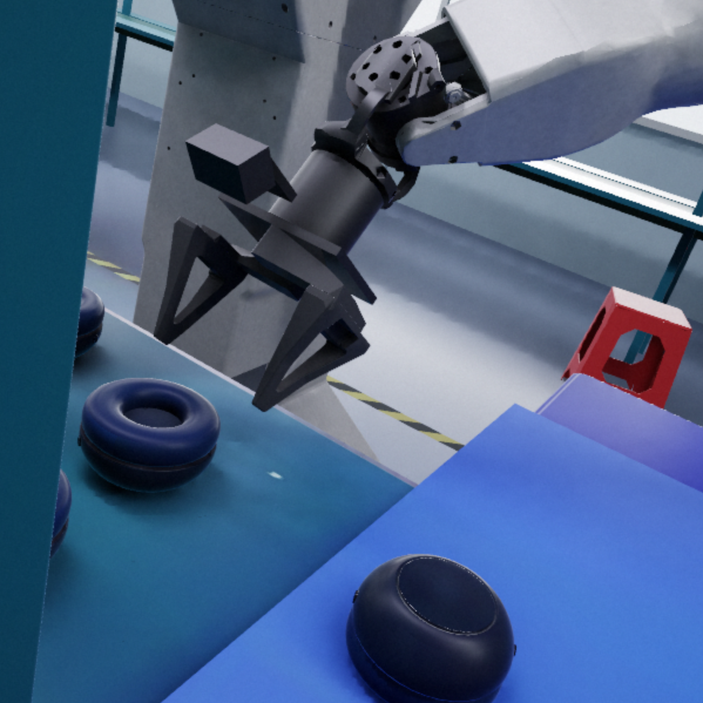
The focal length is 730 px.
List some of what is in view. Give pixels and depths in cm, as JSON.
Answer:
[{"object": "dark navy ear cup", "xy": [451, 662], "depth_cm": 32.0}]

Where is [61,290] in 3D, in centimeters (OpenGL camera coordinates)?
(-7.0, 1.5, -17.7)

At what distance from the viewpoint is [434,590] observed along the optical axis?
0.346 metres

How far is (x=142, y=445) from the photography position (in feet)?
1.318

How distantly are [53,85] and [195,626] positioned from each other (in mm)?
274

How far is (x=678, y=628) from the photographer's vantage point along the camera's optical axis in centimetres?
44.7

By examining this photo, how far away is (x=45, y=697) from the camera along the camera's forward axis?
29.7 centimetres

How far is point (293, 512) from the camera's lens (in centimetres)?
45.4

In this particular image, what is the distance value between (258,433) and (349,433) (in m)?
0.741

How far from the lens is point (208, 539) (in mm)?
410

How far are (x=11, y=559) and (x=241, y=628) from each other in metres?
0.179

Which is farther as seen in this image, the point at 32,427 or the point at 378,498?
the point at 378,498

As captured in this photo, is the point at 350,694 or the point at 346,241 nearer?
the point at 350,694

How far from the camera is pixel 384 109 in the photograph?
0.453 meters

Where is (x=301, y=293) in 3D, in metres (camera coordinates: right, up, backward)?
(-0.034, 0.038, -0.487)

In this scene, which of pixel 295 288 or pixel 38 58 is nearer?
pixel 38 58

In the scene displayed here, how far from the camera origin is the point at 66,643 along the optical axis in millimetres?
323

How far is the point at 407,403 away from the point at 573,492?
1864 mm
